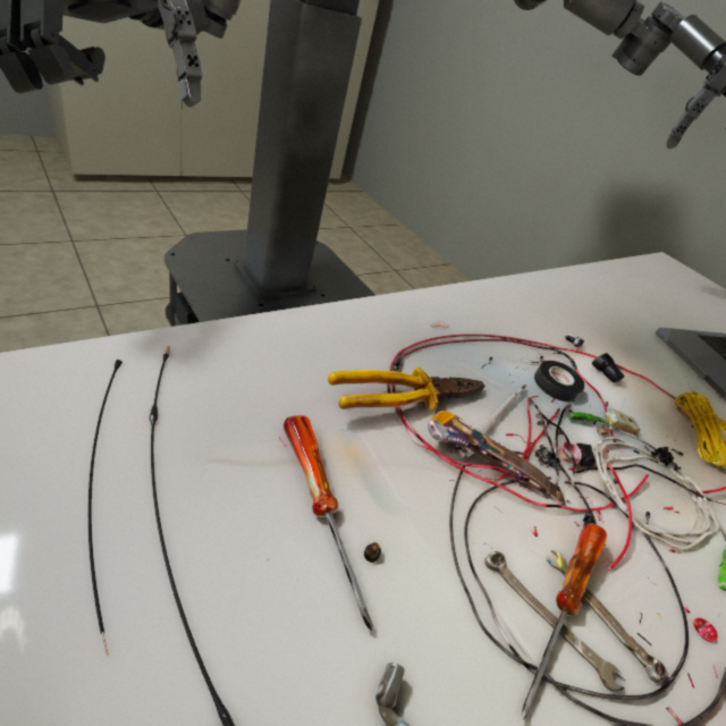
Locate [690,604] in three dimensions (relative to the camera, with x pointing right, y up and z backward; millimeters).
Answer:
(322, -237, -467)

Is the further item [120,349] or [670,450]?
[670,450]

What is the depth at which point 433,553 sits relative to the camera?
0.438 m

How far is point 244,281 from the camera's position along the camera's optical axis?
4.193 ft

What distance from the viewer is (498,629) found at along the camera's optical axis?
0.398m

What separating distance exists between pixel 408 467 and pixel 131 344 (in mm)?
342

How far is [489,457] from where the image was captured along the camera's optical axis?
52.2 cm

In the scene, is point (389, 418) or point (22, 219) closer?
point (389, 418)

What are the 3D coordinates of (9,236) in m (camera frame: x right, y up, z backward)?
(-1.363, 0.488, -1.832)

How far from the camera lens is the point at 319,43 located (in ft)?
3.001

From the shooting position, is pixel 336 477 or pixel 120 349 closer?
pixel 336 477

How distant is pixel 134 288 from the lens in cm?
178.5

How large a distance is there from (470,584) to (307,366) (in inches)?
11.83

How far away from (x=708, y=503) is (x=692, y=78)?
165.1cm

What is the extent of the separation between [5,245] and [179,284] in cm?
108.6

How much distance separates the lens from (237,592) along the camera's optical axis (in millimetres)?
370

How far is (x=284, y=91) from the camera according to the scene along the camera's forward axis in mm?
964
